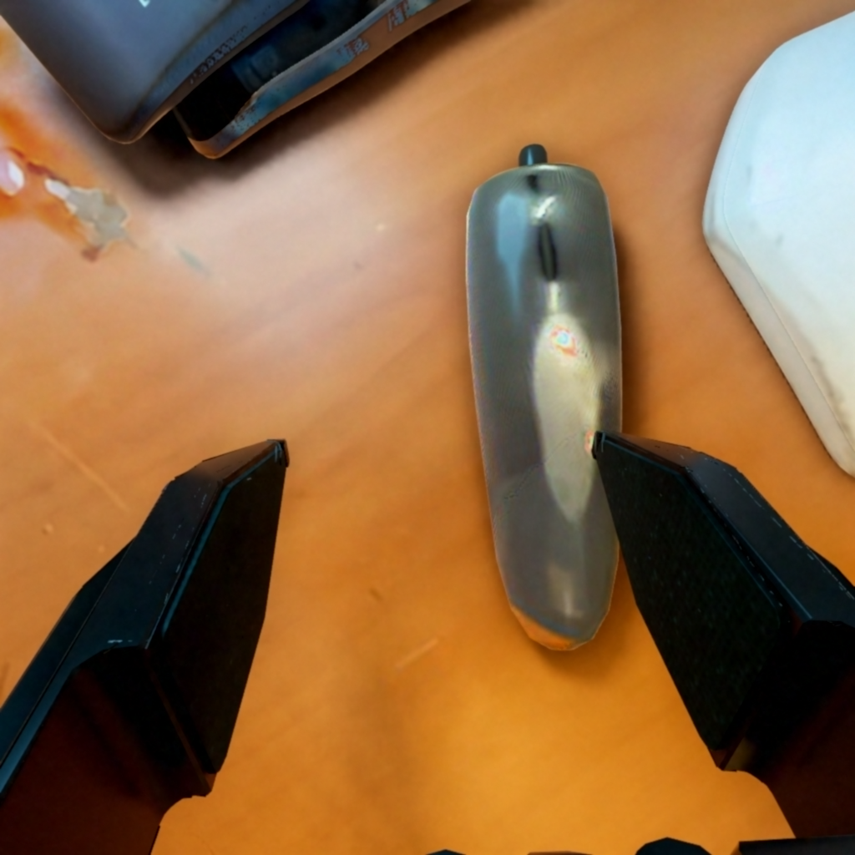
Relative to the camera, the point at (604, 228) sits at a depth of 5.0 inches.
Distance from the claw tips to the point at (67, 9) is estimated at 5.0 inches.
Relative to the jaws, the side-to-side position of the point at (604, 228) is 1.7 inches to the right.
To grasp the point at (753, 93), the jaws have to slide right.
